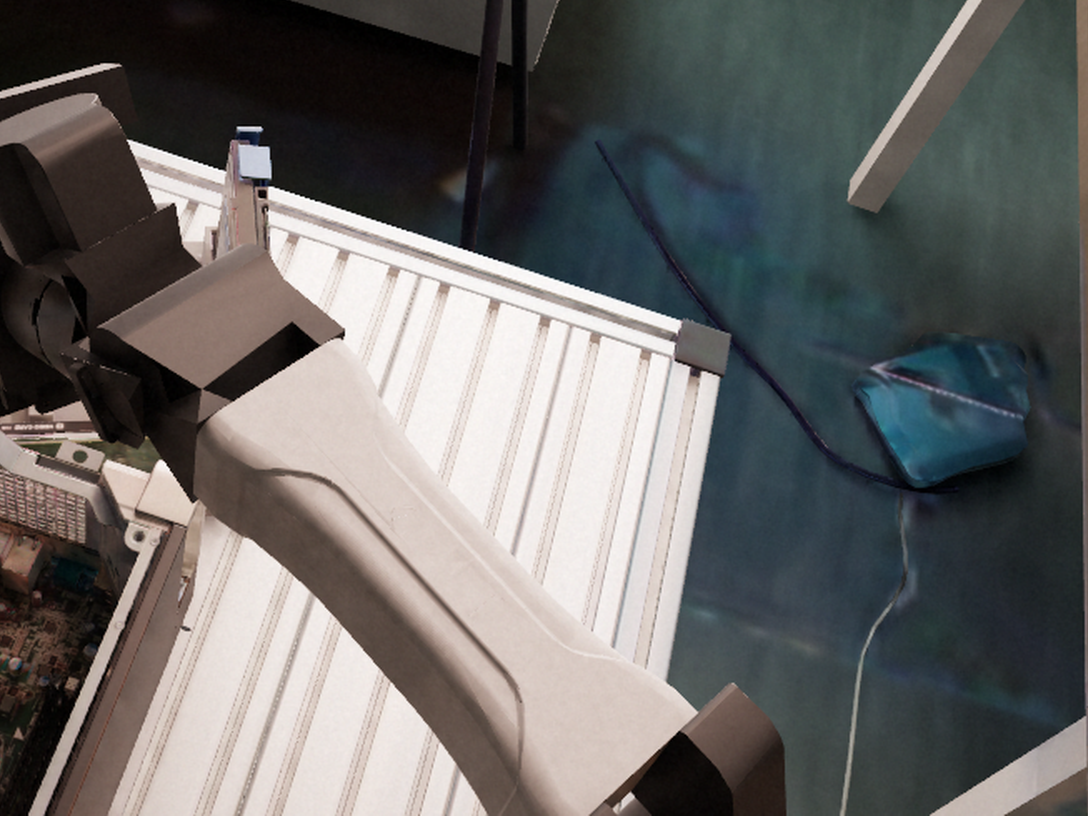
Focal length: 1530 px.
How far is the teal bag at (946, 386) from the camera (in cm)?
223.8
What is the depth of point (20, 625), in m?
0.930
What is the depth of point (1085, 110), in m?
1.538
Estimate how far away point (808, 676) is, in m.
1.954
